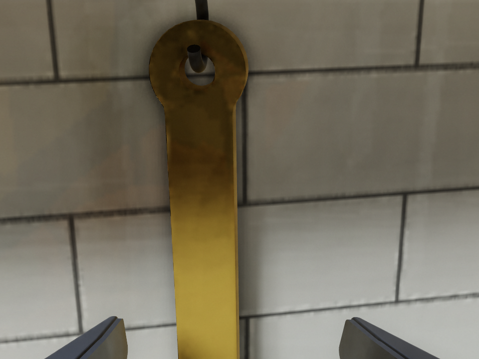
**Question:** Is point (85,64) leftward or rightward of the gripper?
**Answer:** Left.

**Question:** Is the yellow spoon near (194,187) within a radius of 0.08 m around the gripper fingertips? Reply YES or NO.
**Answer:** YES.

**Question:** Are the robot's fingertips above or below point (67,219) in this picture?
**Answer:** Below.

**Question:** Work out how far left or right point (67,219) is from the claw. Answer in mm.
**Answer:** Left: 45 mm.

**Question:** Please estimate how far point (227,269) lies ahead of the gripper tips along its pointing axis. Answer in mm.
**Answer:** Around 22 mm.

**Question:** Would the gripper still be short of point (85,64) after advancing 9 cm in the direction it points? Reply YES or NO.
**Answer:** NO.

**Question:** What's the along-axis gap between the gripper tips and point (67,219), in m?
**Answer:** Around 0.042 m.

